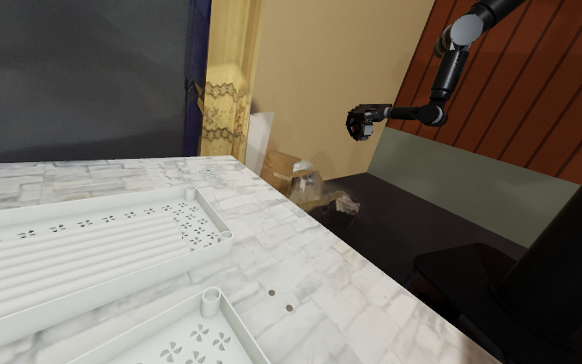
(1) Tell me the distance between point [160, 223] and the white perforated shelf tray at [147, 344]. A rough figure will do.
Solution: 6 inches.
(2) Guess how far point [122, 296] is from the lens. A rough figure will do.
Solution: 8 inches.
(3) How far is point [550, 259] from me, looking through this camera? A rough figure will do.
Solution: 22 inches.
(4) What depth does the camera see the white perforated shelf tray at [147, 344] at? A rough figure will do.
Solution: 7 inches.
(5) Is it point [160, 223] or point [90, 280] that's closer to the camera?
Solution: Point [90, 280].
